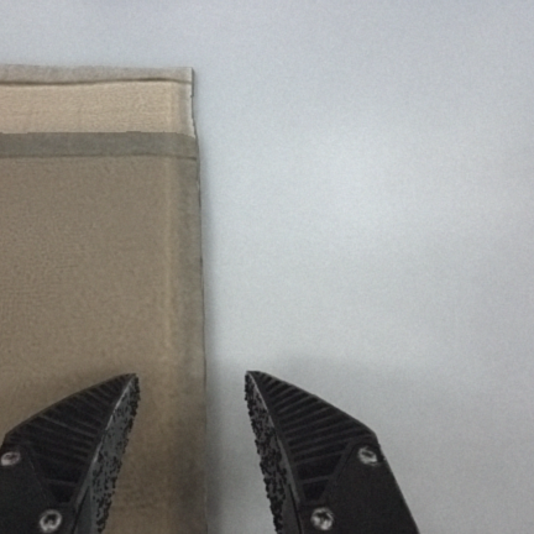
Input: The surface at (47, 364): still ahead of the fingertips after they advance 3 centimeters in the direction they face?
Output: no
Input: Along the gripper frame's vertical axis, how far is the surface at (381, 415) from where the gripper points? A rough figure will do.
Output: down: 2 centimeters
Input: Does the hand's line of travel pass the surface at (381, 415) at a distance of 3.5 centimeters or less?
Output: no
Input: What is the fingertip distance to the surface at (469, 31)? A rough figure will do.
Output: roughly 29 centimeters
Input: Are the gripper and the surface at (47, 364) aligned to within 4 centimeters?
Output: no
